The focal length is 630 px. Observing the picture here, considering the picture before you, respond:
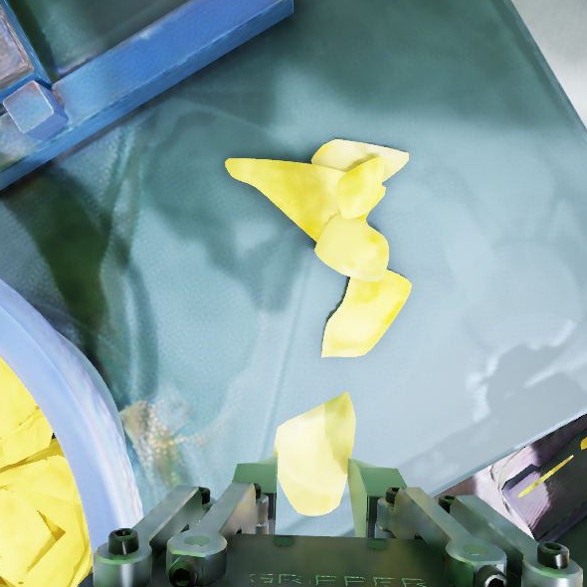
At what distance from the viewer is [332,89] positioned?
0.35 meters

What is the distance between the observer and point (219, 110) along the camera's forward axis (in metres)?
0.36

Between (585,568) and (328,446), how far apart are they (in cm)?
36.3

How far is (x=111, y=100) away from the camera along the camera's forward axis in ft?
1.09

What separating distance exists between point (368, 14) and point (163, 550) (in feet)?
1.02

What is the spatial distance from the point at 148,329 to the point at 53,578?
0.14 meters

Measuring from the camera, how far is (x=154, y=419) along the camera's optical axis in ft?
1.22

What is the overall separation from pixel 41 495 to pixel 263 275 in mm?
160

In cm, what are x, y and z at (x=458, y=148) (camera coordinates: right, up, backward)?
(9.2, 8.1, -35.2)

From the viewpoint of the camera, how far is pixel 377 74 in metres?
0.35

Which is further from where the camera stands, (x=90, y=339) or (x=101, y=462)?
(x=90, y=339)

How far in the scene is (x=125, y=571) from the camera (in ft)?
0.35

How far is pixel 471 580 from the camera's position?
4.41 inches

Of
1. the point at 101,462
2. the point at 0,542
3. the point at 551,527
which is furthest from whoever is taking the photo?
the point at 551,527

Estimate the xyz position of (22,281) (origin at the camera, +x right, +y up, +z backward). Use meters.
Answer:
(-0.158, 0.007, -0.369)

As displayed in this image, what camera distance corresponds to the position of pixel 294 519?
371 millimetres
